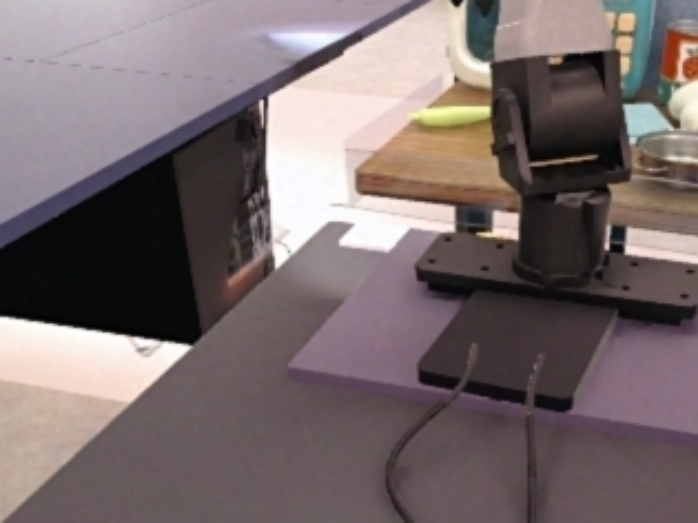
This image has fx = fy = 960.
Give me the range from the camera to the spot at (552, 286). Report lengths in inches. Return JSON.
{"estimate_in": 25.3}
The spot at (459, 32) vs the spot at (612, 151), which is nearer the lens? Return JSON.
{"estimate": "spot at (612, 151)"}
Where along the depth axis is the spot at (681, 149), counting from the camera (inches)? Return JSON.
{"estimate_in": 36.6}
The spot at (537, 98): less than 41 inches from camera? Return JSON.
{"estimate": true}
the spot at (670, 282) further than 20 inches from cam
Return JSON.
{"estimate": true}
